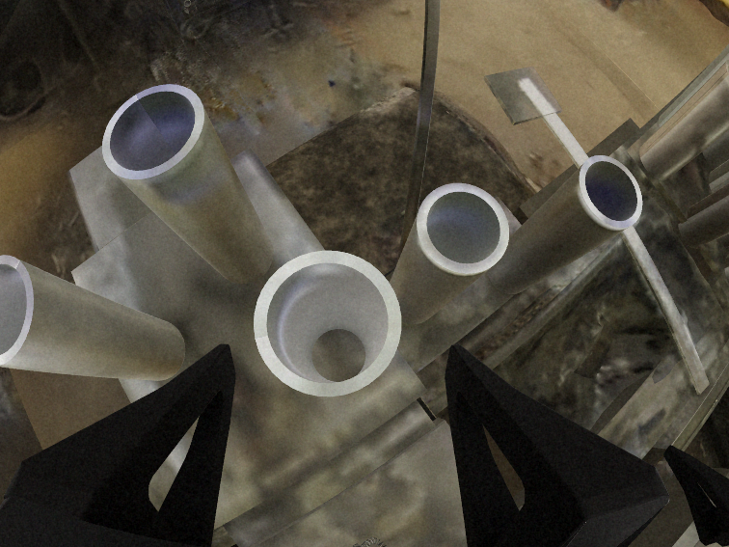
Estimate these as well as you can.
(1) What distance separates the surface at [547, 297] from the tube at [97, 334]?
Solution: 37.5cm.
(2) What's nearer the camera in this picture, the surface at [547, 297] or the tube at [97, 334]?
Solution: The tube at [97, 334].
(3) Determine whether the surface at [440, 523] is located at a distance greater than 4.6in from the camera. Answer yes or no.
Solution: Yes.
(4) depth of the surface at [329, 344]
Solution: 29.0cm.
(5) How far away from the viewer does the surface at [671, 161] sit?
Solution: 36.7cm.
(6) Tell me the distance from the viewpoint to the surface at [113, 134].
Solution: 14.3cm.
